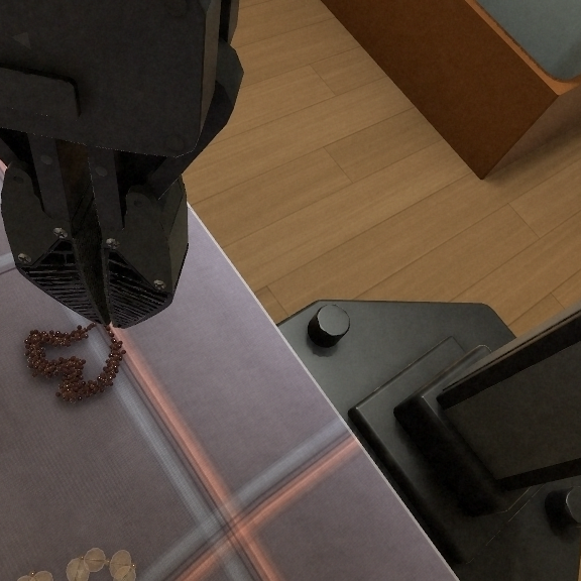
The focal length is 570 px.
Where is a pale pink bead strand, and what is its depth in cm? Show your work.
Location: (117, 564)
Edge pixels: (67, 564), (135, 564)
Size in the image = 135 − 67 = 68 px
Physical size ≈ 2.9 cm
Depth = focal length × physical size ÷ size in the image = 570 × 2.9 ÷ 68 = 24.3 cm
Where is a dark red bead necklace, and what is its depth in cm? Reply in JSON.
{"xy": [109, 372], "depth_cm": 29.1}
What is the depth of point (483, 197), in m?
1.497
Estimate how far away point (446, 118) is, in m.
1.519
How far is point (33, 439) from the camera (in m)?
0.271
